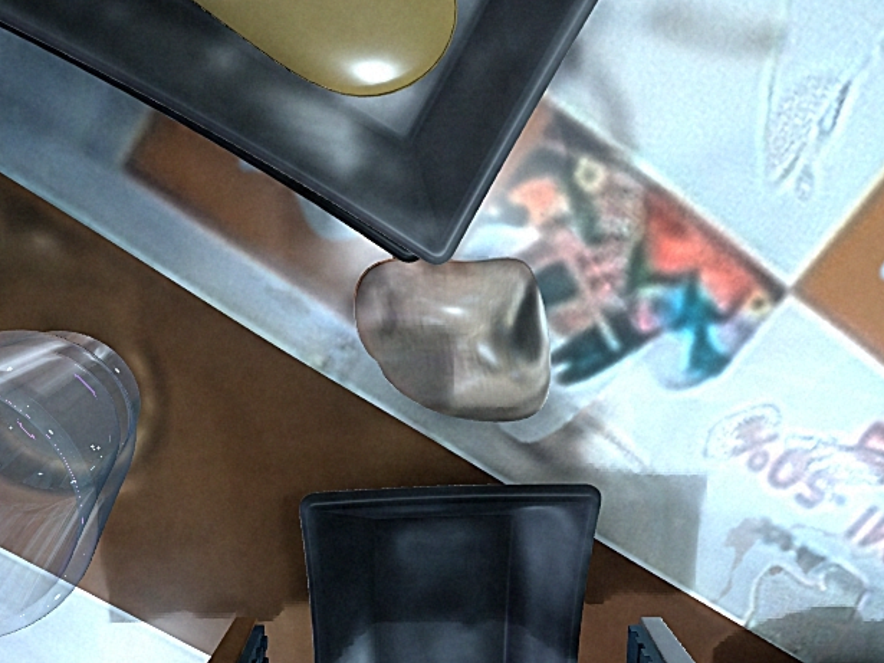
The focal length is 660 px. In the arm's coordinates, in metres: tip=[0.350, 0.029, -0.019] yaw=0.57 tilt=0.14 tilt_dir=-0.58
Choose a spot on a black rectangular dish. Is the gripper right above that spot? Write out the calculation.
Black rectangular dish: at (408, 593)
Where the gripper would land: (441, 602)
Gap right in the image ≈ -0.008 m
Gap up in the image ≈ 0.004 m
Image right, in the arm's axes = (cos(yaw), sin(yaw)) = (cos(0.57), sin(0.57)) = (0.842, 0.540)
Image up, in the arm's axes = (-sin(yaw), cos(yaw)) = (-0.540, 0.842)
Move = gap right × image right + gap up × image up = -0.008 × (0.842, 0.540) + 0.004 × (-0.540, 0.842) = (-0.009, -0.001) m
Target = tip + move = (0.350, 0.029) + (-0.009, -0.001) = (0.341, 0.028) m
Length of the move = √((-0.009)² + (-0.001)²) = 0.009 m
Lined up (within 0.02 m)? 0.009 < 0.02, so yes
